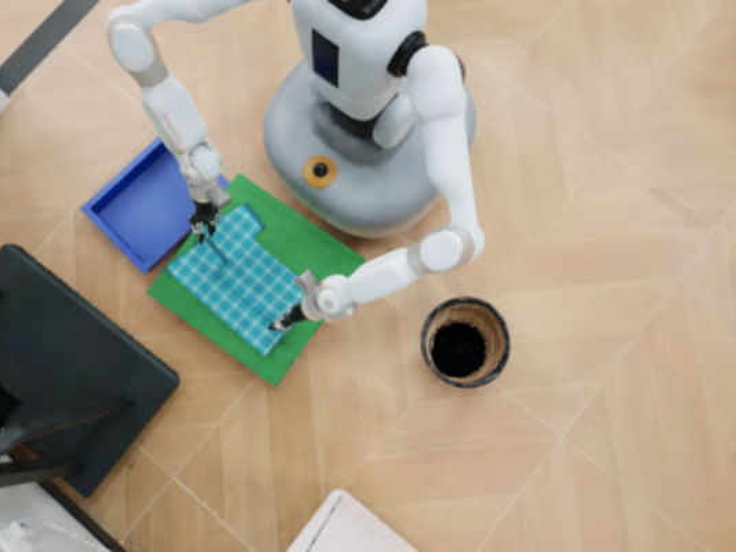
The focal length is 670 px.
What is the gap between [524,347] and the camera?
1.995 m

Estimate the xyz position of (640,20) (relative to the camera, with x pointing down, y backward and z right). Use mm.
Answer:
(-838, -2200, 890)

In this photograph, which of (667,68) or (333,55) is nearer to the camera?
(333,55)

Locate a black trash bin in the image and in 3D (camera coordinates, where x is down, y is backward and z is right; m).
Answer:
(453, 342), at (0.199, -1.991, 0.254)

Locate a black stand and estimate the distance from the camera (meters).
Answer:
(15, 348), 1.952 meters

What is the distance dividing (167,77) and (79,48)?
97.2 centimetres

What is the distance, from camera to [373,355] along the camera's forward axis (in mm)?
2004

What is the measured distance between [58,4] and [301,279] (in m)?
1.440

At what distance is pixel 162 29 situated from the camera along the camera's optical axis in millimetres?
2251

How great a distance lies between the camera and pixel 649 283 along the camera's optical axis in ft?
6.632

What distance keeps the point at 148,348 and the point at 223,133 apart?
724 mm

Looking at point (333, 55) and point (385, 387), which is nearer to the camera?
point (333, 55)

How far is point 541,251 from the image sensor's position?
2052mm

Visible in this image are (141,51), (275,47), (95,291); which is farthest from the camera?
(275,47)

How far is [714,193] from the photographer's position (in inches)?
81.57

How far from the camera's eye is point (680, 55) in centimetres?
217.0

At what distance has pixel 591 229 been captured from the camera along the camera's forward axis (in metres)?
2.061

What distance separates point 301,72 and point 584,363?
3.874 feet

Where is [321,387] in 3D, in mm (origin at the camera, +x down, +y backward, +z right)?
(330, -1990, -140)
